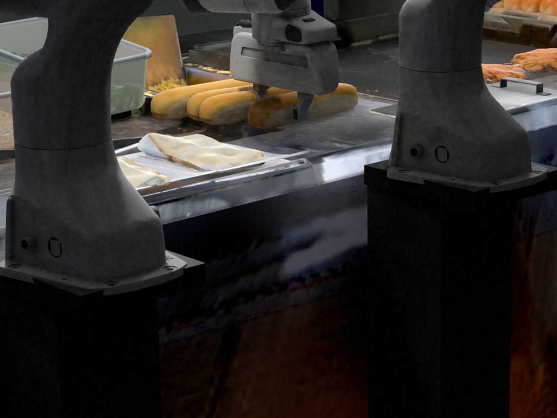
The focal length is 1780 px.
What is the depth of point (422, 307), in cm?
240.1
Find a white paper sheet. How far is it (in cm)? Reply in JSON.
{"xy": [173, 178], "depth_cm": 237.6}
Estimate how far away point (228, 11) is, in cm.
254.8
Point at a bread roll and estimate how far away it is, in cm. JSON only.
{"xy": [215, 105], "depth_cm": 266.5}
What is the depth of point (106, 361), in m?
2.023
